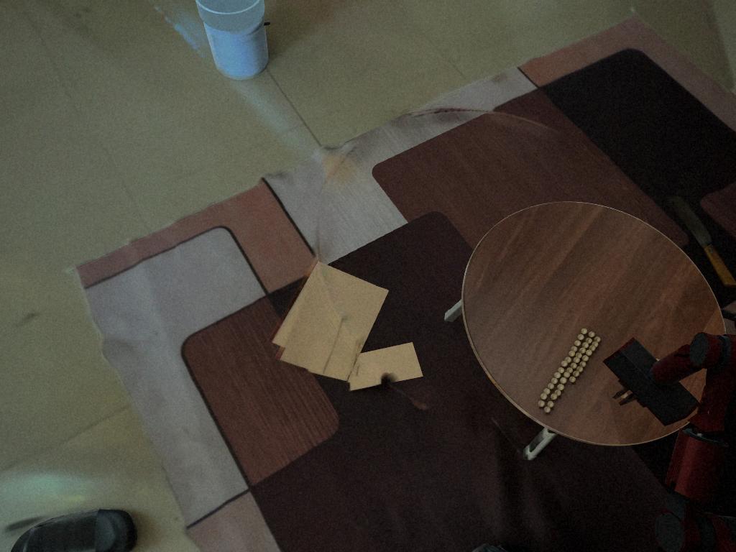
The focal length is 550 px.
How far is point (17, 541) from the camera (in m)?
1.272
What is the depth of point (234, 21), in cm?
177.2
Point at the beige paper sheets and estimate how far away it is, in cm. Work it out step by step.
Position in the image: (343, 312)
Edge pixels: (338, 379), (378, 286)
Size in the image = √((378 − 338)² + (379 − 286)²) = 101 px
True size ≈ 30.7 cm
Distance from the camera = focal length × true size / size in the image = 550 × 30.7 / 101 = 167.2 cm
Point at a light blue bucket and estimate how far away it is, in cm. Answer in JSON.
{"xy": [230, 46], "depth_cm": 186.4}
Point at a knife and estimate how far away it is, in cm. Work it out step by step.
Position in the image: (703, 232)
Edge pixels: (674, 196), (708, 243)
Size in the image = √((708 − 674)² + (243 − 196)²) = 58 px
True size ≈ 19.0 cm
Distance from the camera = focal length × true size / size in the image = 550 × 19.0 / 58 = 180.2 cm
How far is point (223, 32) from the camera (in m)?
1.816
